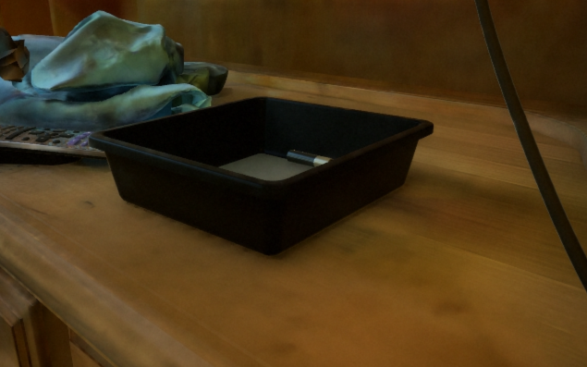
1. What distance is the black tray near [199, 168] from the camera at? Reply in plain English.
It's about 11.6 inches away.
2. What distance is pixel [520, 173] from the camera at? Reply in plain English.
It's about 16.9 inches away.
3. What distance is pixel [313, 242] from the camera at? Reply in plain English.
It's about 12.5 inches away.
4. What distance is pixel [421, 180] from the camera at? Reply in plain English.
It's about 16.4 inches away.
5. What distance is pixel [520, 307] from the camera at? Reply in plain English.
It's about 9.9 inches away.
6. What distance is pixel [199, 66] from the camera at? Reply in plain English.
It's about 29.4 inches away.
